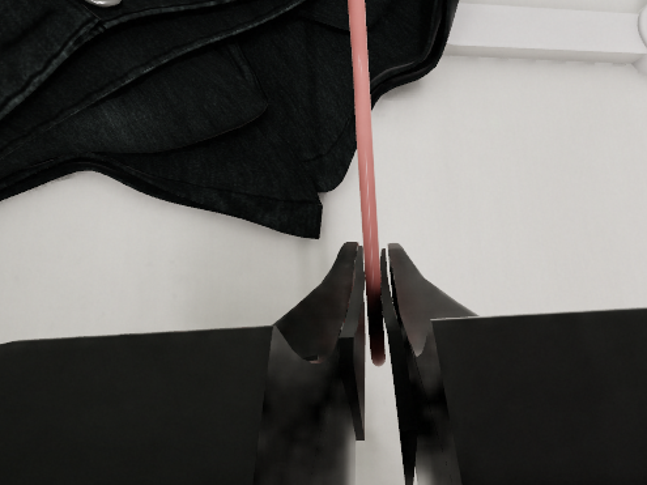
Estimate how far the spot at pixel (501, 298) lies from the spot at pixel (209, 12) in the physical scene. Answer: 22.9 centimetres
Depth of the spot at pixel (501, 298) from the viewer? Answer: 28.3 centimetres
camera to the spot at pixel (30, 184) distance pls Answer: 28.1 centimetres
